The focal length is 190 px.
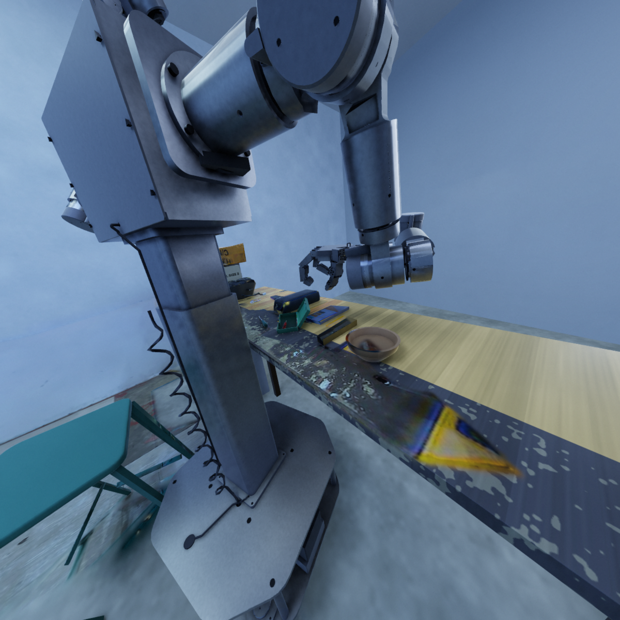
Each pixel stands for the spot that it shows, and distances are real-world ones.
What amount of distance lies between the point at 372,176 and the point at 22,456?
4.134 ft

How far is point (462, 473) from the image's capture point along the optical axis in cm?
22.1

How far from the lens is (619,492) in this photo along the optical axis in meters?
0.192

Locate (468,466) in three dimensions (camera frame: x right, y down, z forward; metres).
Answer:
(0.186, 0.185, 0.227)

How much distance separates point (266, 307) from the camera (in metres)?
0.914

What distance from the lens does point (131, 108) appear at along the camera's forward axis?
24.1cm

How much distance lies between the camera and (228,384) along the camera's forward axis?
1.624 feet

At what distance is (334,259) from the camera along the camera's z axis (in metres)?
0.579

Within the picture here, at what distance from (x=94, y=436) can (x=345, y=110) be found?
44.32 inches

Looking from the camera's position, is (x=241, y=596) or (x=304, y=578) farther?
(x=304, y=578)

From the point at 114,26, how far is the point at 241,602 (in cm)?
101.0

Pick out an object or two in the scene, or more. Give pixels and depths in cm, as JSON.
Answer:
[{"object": "long rectangular bar", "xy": [334, 331], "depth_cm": 55.5}, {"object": "round brown container", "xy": [364, 340], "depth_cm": 46.9}, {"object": "green case", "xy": [291, 326], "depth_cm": 67.0}, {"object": "green stool", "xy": [57, 472], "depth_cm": 55.7}]

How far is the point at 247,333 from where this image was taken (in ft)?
2.173

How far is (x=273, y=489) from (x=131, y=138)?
89.6cm

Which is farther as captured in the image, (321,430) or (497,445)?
(321,430)

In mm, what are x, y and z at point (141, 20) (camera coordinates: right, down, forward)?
(-187, -321, 214)

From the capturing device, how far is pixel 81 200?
1.326 ft

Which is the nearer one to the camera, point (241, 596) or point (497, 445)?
point (497, 445)
